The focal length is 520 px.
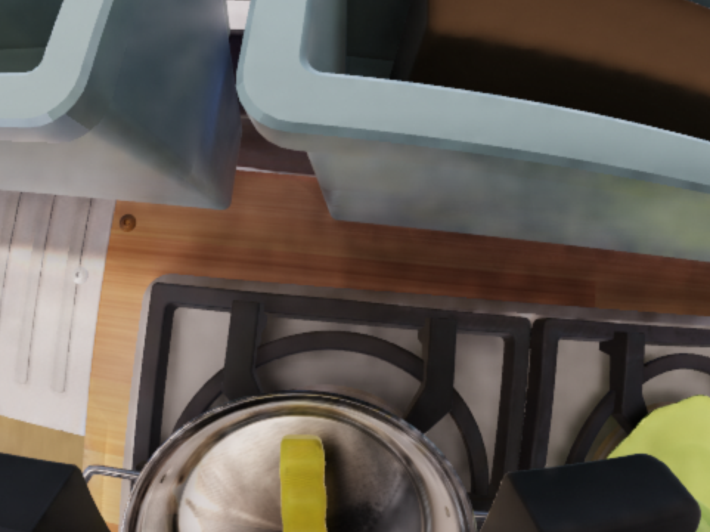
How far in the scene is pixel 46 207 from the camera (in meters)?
0.193

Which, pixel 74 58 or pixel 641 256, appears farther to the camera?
pixel 641 256

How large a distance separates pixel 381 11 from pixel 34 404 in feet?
0.633

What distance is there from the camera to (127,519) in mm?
122

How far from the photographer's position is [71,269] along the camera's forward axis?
0.190 meters

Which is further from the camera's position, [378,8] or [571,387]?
[571,387]

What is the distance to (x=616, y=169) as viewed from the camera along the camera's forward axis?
35mm

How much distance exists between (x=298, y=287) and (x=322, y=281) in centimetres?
1.2

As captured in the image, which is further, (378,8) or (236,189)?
(236,189)

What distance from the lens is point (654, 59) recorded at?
0.069 metres

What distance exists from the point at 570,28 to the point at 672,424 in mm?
155

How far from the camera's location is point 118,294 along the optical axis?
19.1 centimetres

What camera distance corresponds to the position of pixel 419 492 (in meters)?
0.157

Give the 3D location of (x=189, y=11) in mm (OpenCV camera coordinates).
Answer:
(-24, -38, 69)

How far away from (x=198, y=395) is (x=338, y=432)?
47mm

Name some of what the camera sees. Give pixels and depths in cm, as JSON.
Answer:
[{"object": "yellow fry", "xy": [298, 491], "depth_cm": 14.4}]

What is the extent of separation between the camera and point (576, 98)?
8.0 centimetres

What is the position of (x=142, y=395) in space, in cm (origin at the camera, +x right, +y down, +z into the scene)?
(-7.2, 4.5, 16.6)
